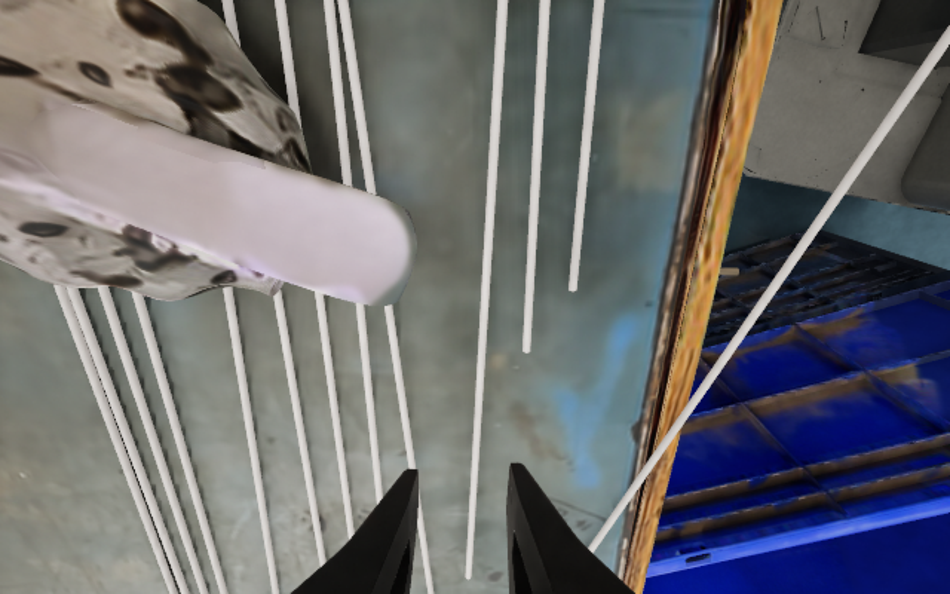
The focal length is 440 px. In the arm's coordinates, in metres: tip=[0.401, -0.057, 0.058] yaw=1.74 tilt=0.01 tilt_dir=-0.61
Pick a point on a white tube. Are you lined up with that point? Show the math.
White tube: pixel (581, 193)
Going straight down, the gripper lands at: (467, 385)
Offset right in the picture ≈ 0.029 m
Offset up in the picture ≈ 0.065 m
Picture right, in the arm's axes = (cos(yaw), sin(yaw)) = (cos(1.74), sin(1.74)) = (-0.168, 0.986)
Picture up, in the arm's axes = (-sin(yaw), cos(yaw)) = (-0.986, -0.168)
Move = offset right · picture right + offset up · picture up = 0.029 · (-0.168, 0.986) + 0.065 · (-0.986, -0.168) = (-0.069, 0.018) m
Goal = tip + move = (0.401, -0.057) + (-0.069, 0.018) = (0.332, -0.039) m
Distance to move = √((-0.069)² + 0.018²) = 0.071 m
Lined up (within 0.02 m)? 0.071 ≥ 0.02, so no
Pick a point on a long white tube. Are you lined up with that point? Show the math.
Long white tube: pixel (469, 553)
Going straight down, the gripper lands at: (467, 385)
Offset right in the picture ≈ 0.003 m
Offset up in the picture ≈ -0.076 m
Picture right, in the arm's axes = (cos(yaw), sin(yaw)) = (cos(1.74), sin(1.74)) = (-0.168, 0.986)
Picture up, in the arm's axes = (-sin(yaw), cos(yaw)) = (-0.986, -0.168)
Move = offset right · picture right + offset up · picture up = 0.003 · (-0.168, 0.986) + (-0.076) · (-0.986, -0.168) = (0.074, 0.016) m
Goal = tip + move = (0.401, -0.057) + (0.074, 0.016) = (0.475, -0.041) m
Distance to move = √(0.074² + 0.016²) = 0.076 m
Lined up (within 0.02 m)? 0.076 ≥ 0.02, so no
